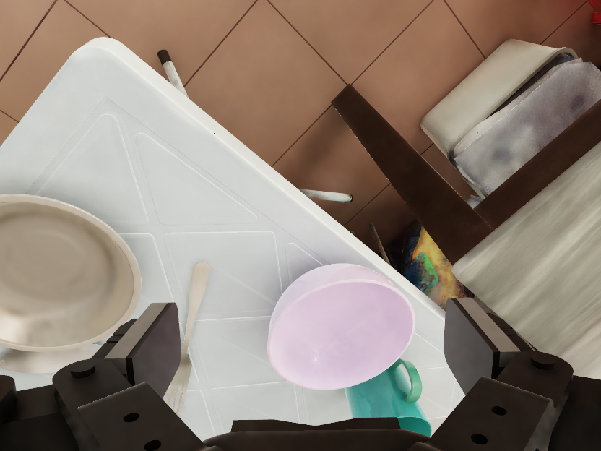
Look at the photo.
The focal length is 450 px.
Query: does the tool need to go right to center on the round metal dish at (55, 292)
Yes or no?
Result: No
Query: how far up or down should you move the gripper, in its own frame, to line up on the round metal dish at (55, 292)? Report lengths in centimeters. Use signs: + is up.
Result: -9.6
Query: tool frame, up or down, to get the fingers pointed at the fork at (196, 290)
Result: down
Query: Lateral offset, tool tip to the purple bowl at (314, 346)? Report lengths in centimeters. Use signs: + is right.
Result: 0.6
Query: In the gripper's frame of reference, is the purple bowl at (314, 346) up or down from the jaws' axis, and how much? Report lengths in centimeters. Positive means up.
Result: -18.4
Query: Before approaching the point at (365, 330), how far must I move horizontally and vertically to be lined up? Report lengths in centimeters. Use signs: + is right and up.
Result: 6.3, -16.8
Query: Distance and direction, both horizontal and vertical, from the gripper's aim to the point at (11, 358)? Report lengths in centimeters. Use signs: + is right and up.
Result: -30.2, -17.1
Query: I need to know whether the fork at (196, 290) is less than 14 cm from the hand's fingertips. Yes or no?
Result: No
